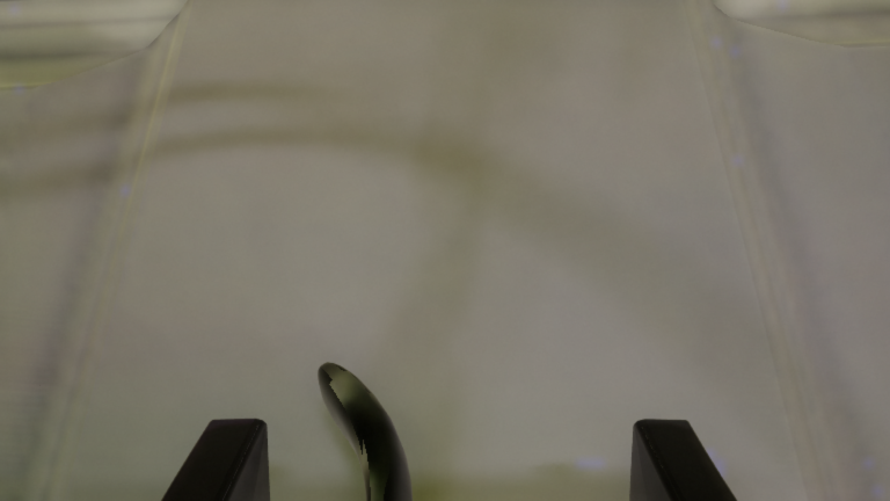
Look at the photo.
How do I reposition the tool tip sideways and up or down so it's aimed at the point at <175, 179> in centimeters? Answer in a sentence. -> Pointing the fingers straight at the point at <175, 179> calls for a shift of 8.2 centimeters left and 2.3 centimeters up.
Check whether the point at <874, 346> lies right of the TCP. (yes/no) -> yes
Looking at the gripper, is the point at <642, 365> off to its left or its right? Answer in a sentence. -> The side of the gripper that the point at <642, 365> is on is the right.
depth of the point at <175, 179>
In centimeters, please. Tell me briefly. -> The scene depth at the point at <175, 179> is 26.9 centimeters.
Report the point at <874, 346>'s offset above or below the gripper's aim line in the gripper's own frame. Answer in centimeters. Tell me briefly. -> Move the gripper 1.4 centimeters down.
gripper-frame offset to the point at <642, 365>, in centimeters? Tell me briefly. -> You'd move 4.9 centimeters right, 1.6 centimeters down and 9.1 centimeters forward.
